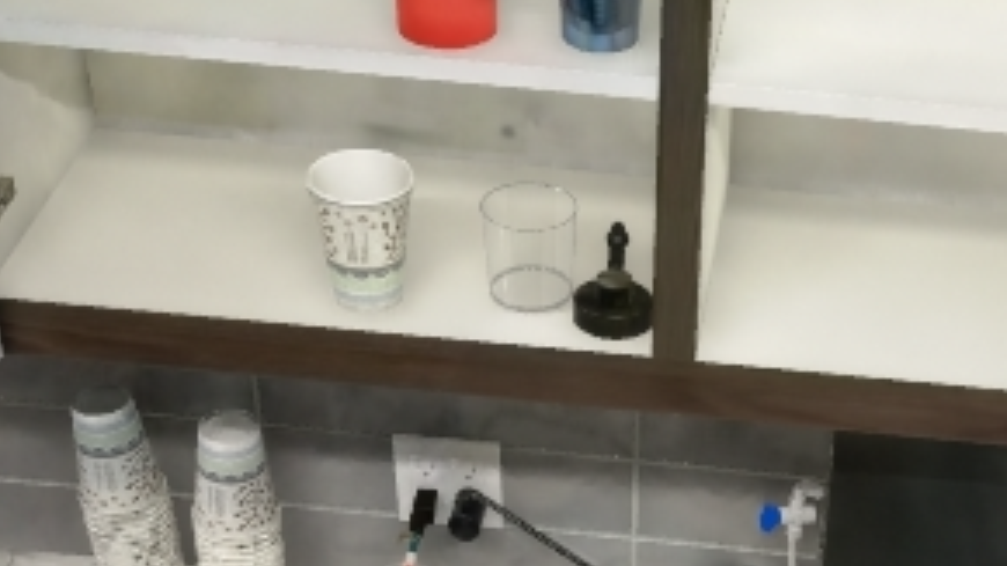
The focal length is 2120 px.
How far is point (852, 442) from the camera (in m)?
2.084
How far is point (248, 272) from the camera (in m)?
1.848
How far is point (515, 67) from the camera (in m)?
1.634
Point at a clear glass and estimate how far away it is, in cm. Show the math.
Location: (522, 223)
Endpoints: (527, 184), (527, 311)
Apparent span = 311 - 184 = 127 px
Real span ≈ 11.3 cm
Distance = focal length × real span / apparent span = 2120 × 11.3 / 127 = 188.6 cm
